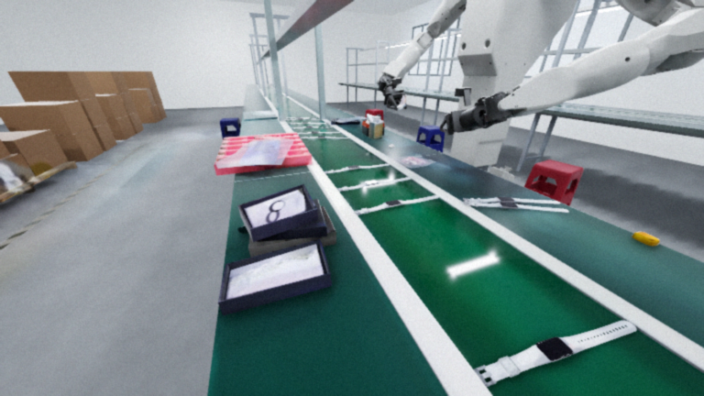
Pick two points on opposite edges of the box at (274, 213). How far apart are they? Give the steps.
Actual size ~ 14.8 cm
Endpoints: (243, 224), (313, 201)
Size in the image = sqrt((313 - 243)**2 + (224 - 201)**2) = 74 px
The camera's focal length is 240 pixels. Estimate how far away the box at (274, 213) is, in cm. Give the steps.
Distance = focal length * actual size / size in the image = 240 * 14.8 / 74 = 48.0 cm
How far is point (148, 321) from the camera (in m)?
1.239
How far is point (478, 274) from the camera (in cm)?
45.7
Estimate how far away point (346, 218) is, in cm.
62.3
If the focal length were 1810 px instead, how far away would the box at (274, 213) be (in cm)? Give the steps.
Distance = focal length * actual size / size in the image = 1810 * 14.8 / 74 = 362.0 cm
